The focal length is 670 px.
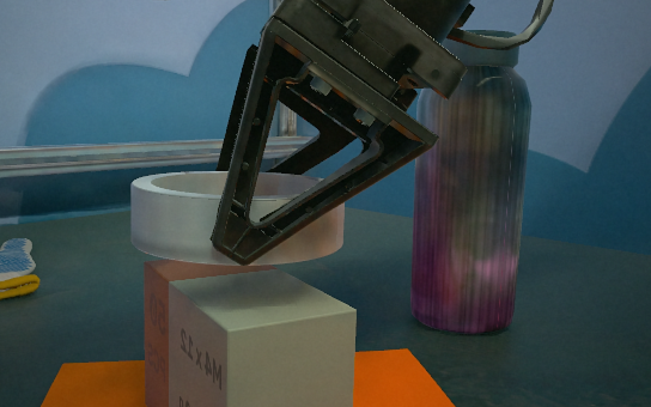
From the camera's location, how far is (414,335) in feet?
1.432

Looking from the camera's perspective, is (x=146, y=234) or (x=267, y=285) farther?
(x=267, y=285)

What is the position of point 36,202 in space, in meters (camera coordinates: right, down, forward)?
(-0.341, -0.001, 0.786)

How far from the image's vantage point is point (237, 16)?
0.987 metres

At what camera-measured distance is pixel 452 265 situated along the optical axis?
1.413 ft

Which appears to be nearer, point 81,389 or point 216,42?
point 81,389

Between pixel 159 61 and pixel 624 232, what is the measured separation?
0.621 meters

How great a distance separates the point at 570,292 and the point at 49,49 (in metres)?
0.616

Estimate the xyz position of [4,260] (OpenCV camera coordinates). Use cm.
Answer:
(-26.8, 4.7, 55.7)

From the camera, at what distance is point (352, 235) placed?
0.750 metres

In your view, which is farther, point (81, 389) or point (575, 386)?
point (575, 386)

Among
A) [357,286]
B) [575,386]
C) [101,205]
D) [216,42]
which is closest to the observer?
[575,386]

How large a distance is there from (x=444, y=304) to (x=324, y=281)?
0.469ft

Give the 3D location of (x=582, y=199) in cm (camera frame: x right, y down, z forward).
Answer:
(30.9, -0.5, 80.4)

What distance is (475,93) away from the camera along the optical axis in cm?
41.2

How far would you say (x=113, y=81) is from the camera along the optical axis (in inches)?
32.89

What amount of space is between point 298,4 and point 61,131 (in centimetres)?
65.9

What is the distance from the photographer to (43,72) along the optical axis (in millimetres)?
763

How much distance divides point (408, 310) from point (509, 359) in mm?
101

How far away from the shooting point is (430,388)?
35.1cm

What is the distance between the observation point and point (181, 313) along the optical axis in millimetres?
267

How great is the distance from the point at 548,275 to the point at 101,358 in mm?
393

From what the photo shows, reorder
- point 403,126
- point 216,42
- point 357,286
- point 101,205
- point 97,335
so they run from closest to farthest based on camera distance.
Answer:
point 403,126 → point 97,335 → point 357,286 → point 101,205 → point 216,42
